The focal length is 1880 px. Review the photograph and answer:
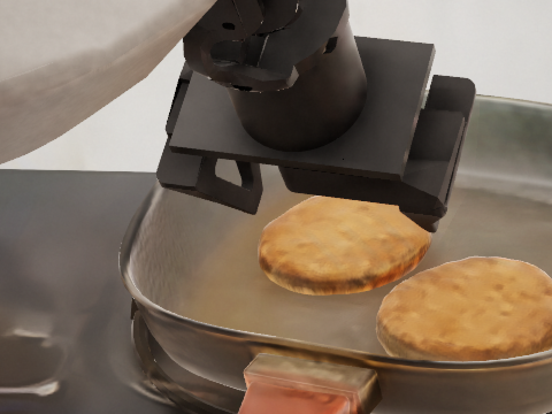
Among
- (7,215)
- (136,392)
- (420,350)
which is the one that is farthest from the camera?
(7,215)

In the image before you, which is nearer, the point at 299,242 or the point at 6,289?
the point at 299,242

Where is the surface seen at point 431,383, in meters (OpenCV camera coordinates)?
(0.062, 0.070, 0.746)

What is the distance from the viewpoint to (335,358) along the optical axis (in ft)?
2.471

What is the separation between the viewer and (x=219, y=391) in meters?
0.859

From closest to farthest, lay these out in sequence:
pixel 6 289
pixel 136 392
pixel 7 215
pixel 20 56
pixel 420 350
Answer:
pixel 20 56
pixel 420 350
pixel 136 392
pixel 6 289
pixel 7 215

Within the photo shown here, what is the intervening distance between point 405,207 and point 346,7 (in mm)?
101

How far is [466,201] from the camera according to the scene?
0.942 m

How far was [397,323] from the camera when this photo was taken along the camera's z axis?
2.667 feet

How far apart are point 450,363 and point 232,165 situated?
0.241m

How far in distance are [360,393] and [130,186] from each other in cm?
33.9

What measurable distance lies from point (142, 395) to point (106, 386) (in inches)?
0.73

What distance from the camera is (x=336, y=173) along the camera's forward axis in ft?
2.568

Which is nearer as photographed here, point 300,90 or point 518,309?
point 300,90

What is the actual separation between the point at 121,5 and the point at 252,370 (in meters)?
0.198

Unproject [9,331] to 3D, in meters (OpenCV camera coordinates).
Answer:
(-0.129, 0.061, 0.914)

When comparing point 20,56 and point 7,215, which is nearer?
point 20,56

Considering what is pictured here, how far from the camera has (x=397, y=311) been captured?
0.822 metres

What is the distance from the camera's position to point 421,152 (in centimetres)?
79.9

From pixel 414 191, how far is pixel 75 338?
8.19 inches

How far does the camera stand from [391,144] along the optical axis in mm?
777

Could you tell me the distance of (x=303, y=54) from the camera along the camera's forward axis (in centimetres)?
72.8

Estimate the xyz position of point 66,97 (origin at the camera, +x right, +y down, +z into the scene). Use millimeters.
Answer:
(-69, -36, 622)
